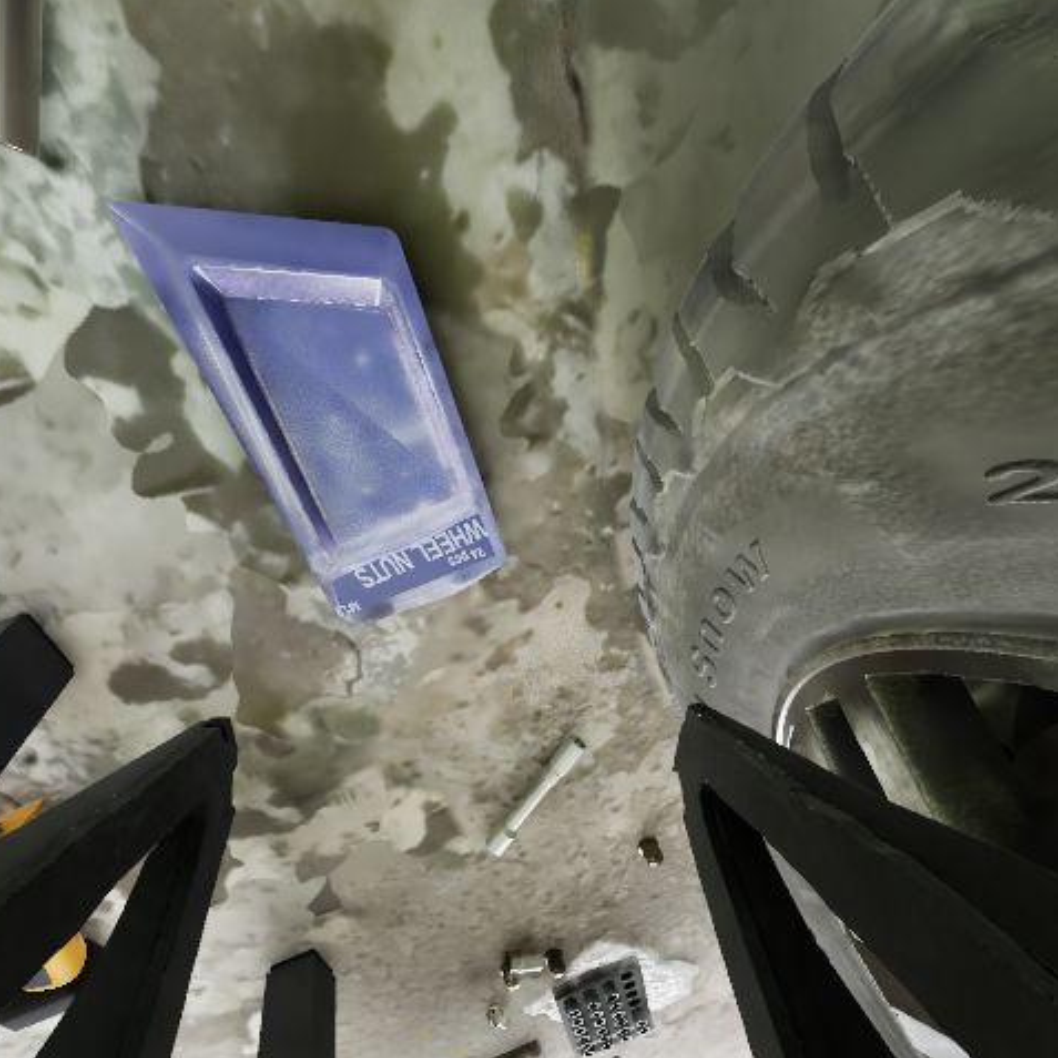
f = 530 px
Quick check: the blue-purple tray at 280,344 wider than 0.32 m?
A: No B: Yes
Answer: A
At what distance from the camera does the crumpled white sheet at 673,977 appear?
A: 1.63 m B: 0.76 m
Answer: B
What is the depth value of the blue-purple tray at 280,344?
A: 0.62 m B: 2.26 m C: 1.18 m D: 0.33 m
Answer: D
